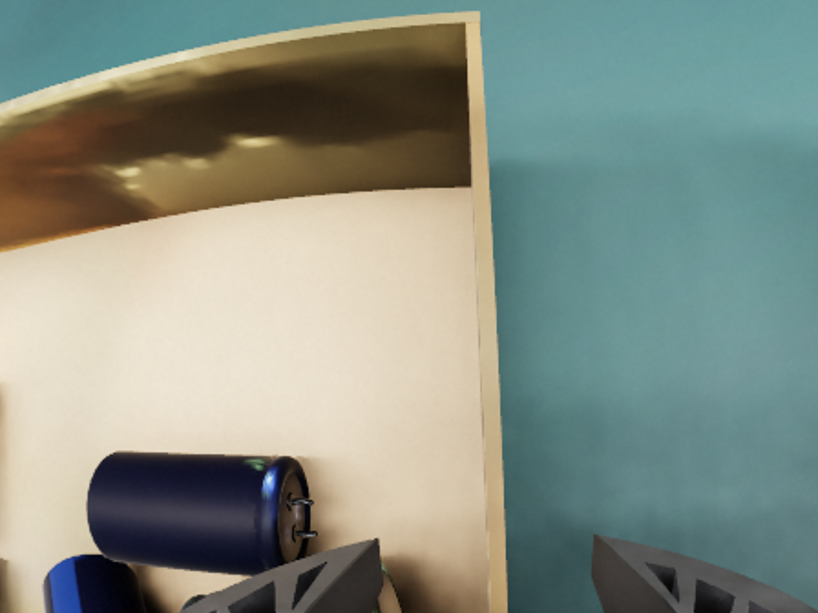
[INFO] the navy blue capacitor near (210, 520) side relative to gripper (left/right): left
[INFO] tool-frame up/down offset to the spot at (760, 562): 32 mm down
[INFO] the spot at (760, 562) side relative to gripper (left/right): right
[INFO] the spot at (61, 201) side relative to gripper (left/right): left
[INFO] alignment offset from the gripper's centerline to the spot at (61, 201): 142 mm left / 92 mm up
